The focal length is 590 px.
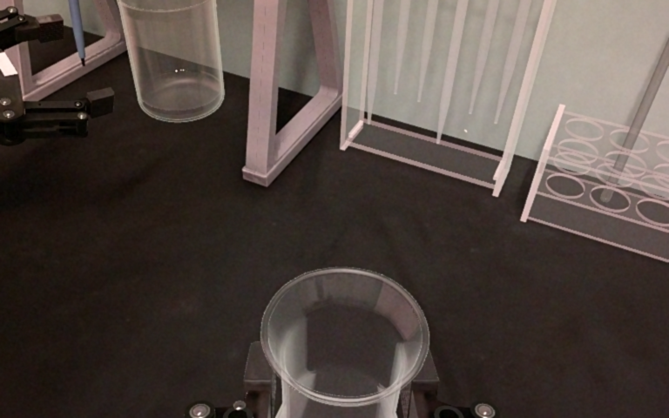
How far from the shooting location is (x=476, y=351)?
0.400 meters

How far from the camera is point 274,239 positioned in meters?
0.475

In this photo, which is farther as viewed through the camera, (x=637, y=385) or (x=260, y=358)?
(x=637, y=385)

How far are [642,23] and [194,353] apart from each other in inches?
16.42

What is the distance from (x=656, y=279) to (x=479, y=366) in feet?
0.569

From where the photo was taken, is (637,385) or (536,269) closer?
(637,385)

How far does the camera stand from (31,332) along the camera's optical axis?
39.8cm

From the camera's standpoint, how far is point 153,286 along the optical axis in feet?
1.421

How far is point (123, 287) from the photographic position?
431 millimetres

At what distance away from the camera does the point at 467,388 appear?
0.378 metres

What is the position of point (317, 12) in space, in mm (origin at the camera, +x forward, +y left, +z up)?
(541, 15, 179)

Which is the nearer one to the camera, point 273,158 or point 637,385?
point 637,385

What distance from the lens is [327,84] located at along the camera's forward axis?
610 mm

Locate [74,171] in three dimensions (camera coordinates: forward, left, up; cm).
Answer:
(53.3, 23.3, 3.4)

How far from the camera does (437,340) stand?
1.329 ft

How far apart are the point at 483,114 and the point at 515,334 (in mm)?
241

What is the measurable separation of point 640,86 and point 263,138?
1.040 ft

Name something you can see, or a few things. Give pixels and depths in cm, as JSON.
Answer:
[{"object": "low test tube rack", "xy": [584, 212], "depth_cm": 50.3}, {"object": "erlenmeyer flask", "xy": [361, 333], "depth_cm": 18.7}, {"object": "tall clear rack", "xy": [360, 10], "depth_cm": 49.9}, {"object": "translucent tube", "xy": [509, 69], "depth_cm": 46.6}, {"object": "long thin rod", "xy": [659, 72], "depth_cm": 45.5}, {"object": "clear glass beaker", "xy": [176, 41], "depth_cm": 53.7}]
